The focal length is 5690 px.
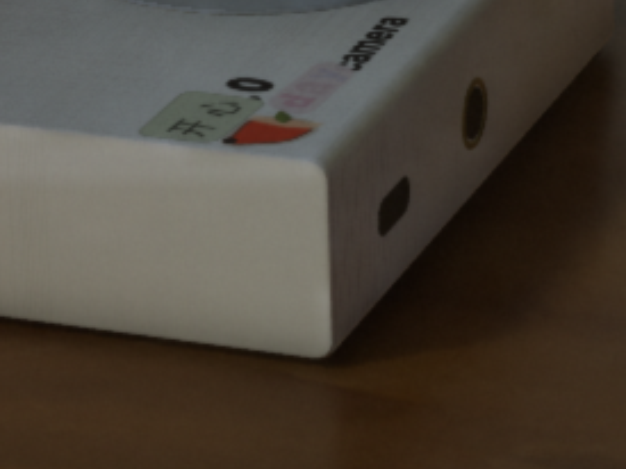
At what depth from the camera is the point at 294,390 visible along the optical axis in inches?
21.81

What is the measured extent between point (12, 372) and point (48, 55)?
0.036 meters

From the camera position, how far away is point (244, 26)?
583 millimetres

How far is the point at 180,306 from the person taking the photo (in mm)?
561

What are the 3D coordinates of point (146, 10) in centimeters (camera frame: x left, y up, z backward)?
(1.7, 2.3, -58.8)

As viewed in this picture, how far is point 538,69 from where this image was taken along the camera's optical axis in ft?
1.996

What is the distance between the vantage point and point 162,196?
55.7cm

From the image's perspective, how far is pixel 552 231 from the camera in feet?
1.928

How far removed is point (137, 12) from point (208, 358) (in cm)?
4.4

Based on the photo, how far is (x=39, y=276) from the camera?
0.566 metres

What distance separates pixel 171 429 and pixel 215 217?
0.023 metres

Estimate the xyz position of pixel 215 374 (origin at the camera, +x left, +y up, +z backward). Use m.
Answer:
(0.010, -0.014, -0.558)

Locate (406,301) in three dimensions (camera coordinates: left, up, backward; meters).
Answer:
(-0.009, -0.007, -0.572)

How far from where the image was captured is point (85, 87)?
56.9cm

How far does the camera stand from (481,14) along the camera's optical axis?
58.8 centimetres
